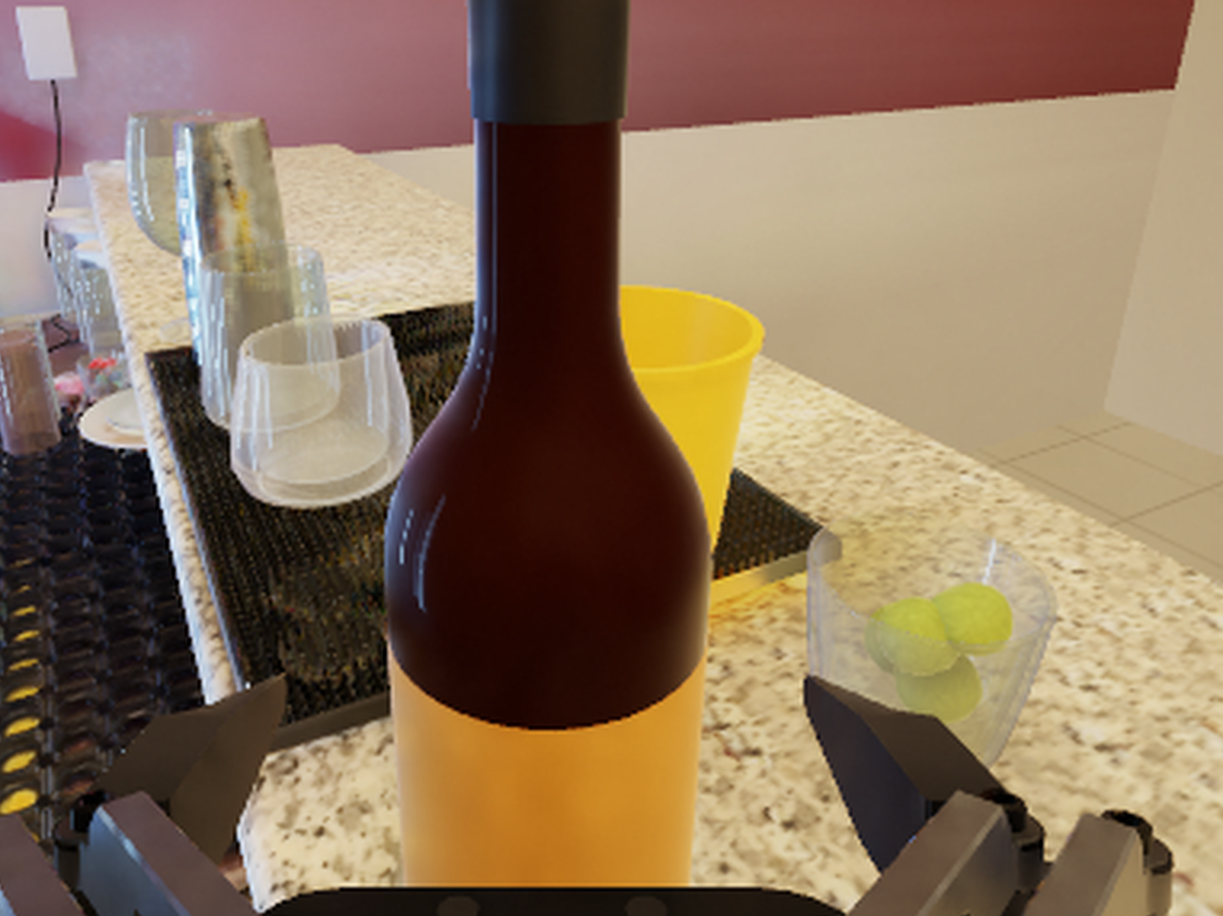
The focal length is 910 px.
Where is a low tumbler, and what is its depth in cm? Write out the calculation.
Pixel: (283, 424)
Endpoints: (230, 411), (409, 411)
Size in the image = 409 - 230 = 179 px
Physical size ≈ 9.6 cm
Distance from the camera = focal length * physical size / size in the image = 910 * 9.6 / 179 = 48.8 cm
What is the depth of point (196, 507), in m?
0.517
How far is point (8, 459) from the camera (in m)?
1.103
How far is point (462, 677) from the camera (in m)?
0.185
